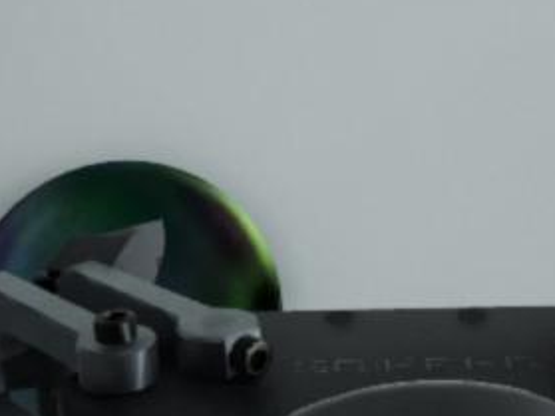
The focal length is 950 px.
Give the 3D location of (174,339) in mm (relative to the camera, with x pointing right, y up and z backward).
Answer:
(-14, -18, -131)

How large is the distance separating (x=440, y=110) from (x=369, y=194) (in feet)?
0.135

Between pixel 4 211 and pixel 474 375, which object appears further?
pixel 4 211

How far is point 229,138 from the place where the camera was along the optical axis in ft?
1.079

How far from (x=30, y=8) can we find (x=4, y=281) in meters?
0.226

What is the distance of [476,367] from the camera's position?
0.125 m

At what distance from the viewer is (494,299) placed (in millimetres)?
304

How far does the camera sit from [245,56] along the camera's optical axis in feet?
1.119

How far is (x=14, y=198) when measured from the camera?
32.3 centimetres

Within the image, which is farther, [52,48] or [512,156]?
[52,48]

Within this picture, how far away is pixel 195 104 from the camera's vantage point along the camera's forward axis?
1.097 feet

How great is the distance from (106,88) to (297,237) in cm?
8.7

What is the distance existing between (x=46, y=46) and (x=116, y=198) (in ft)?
0.235

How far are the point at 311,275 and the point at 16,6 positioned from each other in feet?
0.483

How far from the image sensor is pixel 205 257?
0.976ft

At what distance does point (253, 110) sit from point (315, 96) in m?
0.022

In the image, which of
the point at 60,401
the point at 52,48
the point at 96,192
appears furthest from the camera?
the point at 52,48

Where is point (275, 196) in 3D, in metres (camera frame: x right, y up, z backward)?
(-0.001, 0.004, -0.320)

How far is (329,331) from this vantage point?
139 millimetres

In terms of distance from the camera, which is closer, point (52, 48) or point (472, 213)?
point (472, 213)

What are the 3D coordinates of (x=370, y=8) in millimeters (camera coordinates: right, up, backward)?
(34, 73, -347)

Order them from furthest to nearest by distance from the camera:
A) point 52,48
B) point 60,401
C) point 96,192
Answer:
point 52,48, point 96,192, point 60,401

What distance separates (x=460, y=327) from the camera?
138mm
